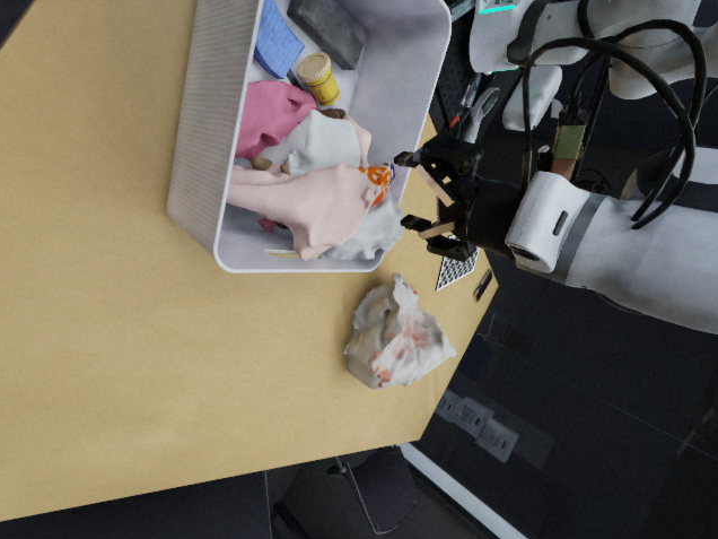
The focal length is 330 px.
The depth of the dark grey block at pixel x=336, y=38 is 48.1 cm.
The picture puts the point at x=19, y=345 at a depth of 36.1 cm.
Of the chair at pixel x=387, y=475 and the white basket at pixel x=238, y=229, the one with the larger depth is the chair.
